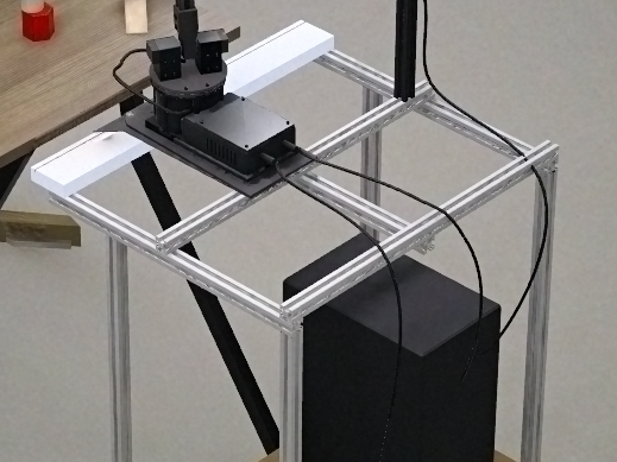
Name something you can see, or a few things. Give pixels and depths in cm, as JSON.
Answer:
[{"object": "red hexagonal block", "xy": [43, 24], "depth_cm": 476.9}]

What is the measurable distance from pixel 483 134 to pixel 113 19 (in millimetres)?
537

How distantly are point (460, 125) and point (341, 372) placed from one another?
36.4 cm

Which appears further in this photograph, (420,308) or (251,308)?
(420,308)

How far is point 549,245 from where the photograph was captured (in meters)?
4.692

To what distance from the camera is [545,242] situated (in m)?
4.584

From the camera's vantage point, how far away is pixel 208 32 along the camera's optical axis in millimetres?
4571

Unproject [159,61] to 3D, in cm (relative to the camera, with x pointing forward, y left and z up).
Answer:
(454.4, 18.7, 21.4)

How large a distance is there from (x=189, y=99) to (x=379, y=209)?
10.98 inches

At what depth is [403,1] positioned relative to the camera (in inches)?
181.82

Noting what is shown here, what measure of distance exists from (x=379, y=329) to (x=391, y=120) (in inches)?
10.71

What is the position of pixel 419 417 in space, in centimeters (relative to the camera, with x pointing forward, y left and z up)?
(468.3, -14.4, -24.2)

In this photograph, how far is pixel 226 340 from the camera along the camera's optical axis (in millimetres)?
5143

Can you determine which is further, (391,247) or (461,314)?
(461,314)

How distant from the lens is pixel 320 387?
480.2cm

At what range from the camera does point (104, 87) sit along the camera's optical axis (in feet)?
15.388

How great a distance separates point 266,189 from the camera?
451.8 cm
